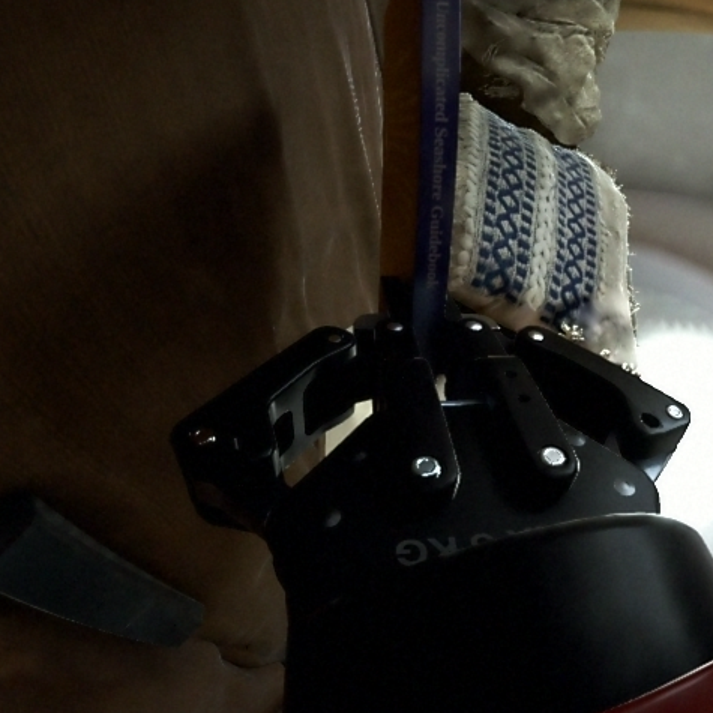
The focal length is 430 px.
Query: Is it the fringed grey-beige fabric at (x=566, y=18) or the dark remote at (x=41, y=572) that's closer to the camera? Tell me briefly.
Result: It's the dark remote.
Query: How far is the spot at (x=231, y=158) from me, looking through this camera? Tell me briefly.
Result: Maybe 19.5 centimeters.
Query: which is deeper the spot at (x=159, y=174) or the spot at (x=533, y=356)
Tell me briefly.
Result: Looks like the spot at (x=159, y=174).
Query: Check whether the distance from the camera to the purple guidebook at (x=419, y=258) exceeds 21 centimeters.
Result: Nope.
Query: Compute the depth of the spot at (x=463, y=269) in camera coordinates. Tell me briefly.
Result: Depth: 49.8 centimeters.
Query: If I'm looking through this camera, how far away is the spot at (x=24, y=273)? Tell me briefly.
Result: The camera is 11.4 centimeters from the spot at (x=24, y=273).
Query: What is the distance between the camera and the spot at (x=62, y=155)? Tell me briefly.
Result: Its depth is about 11.2 centimeters.
